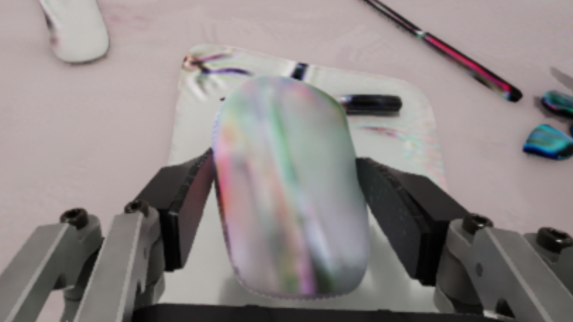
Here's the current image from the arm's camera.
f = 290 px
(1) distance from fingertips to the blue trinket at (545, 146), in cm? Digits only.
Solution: 22.4
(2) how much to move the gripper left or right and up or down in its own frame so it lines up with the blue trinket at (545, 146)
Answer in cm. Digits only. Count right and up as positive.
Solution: (20.3, -2.3)
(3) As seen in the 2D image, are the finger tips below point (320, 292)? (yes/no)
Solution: no
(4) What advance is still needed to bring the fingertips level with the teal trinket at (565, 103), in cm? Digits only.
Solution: 12.3
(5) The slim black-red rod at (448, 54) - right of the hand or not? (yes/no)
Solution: yes
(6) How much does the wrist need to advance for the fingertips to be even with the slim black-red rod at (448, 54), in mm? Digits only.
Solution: 156
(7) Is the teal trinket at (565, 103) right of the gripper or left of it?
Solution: right
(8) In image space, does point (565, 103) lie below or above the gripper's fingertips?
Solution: above
